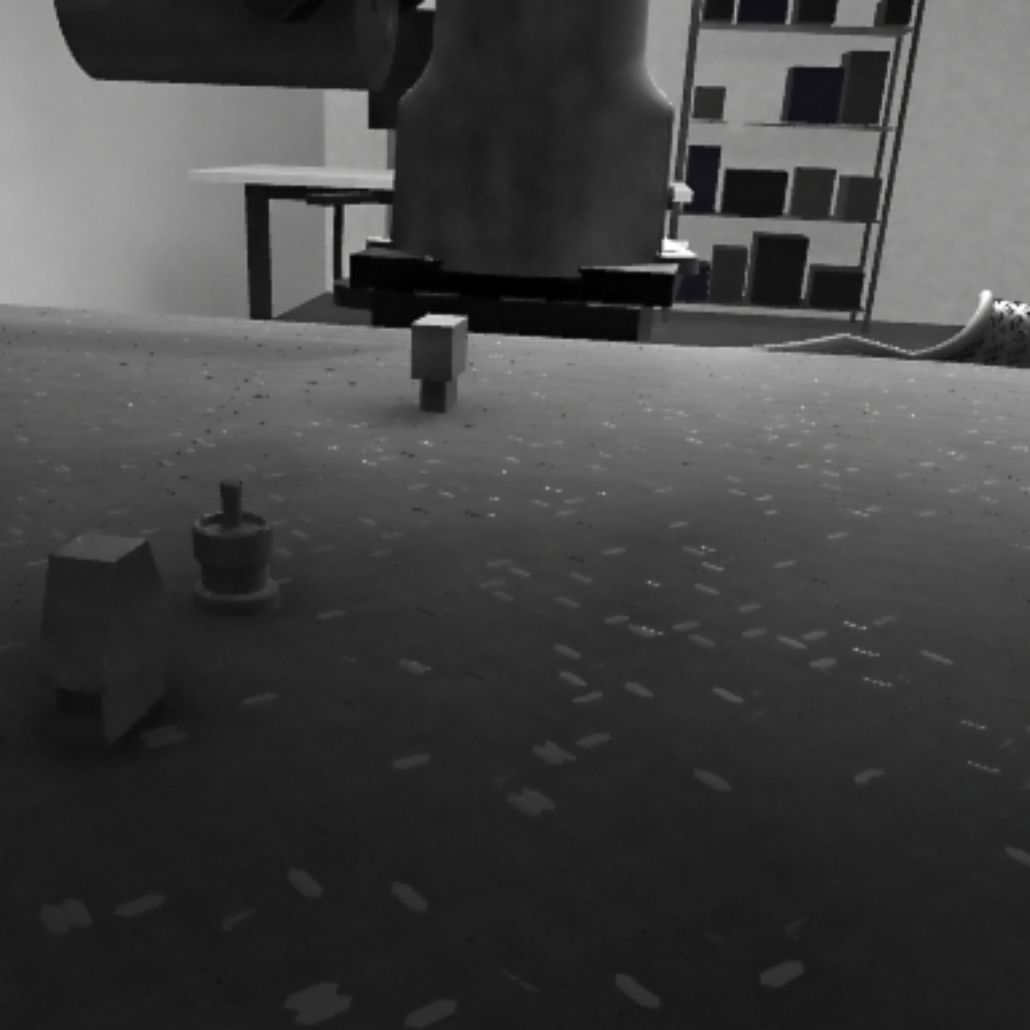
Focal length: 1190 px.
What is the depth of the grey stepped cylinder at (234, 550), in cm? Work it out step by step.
True size ≈ 2.3 cm
Endpoints: (232, 479), (237, 615)
Apparent size = √((237 - 232)² + (615 - 479)²) = 136 px
Depth = focal length × true size / apparent size = 1190 × 2.3 / 136 = 20.1 cm
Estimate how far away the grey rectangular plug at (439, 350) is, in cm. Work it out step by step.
True size ≈ 2.9 cm
Endpoints: (439, 314), (439, 414)
Apparent size = 414 - 314 = 100 px
Depth = focal length × true size / apparent size = 1190 × 2.9 / 100 = 34.5 cm
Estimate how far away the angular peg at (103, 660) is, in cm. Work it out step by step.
True size ≈ 2.9 cm
Endpoints: (94, 747), (117, 535)
Apparent size = √((117 - 94)² + (747 - 535)²) = 213 px
Depth = focal length × true size / apparent size = 1190 × 2.9 / 213 = 16.2 cm
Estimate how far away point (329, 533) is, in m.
0.247
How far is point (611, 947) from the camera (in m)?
0.124
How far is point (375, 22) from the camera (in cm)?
22.4
